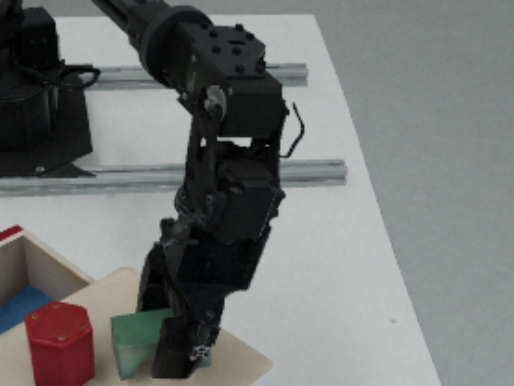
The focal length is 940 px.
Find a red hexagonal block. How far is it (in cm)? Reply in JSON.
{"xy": [73, 364], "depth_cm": 57.1}
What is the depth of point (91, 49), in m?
1.153
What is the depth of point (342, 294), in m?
0.833
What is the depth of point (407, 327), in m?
0.804
